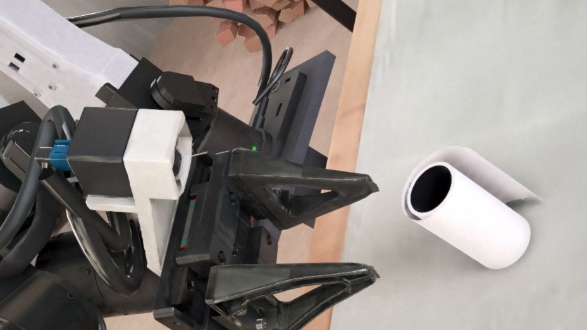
Can you tell if the white paper roll at x=453, y=186 is more than 20 cm away from the camera?
yep
depth of the spot at pixel x=152, y=246
Use centimetres. A rough figure will do.
29 cm
Please estimate how far the white paper roll at x=453, y=186 lies from the spot at pixel x=331, y=175. Use centimetres. A rough figure will do.
8 cm
In this picture, how far from the camera is the spot at pixel x=278, y=76? Use centimetres. A rough figure will do.
53 cm
From this vantage point, how far off is the spot at pixel x=579, y=196? Use centimetres. A rough figure will do.
27 cm
By how much does the camera's distance to the spot at pixel x=331, y=175 exceed its distance to the spot at pixel x=93, y=184? Use centimetres. A rough figure will do.
5 cm
what depth is the spot at pixel x=250, y=272 at
Use centimetres. A rough figure will do.
28 cm
Quick one: depth of the spot at pixel x=473, y=160? Use centimetres. A rough figure will do.
28 cm
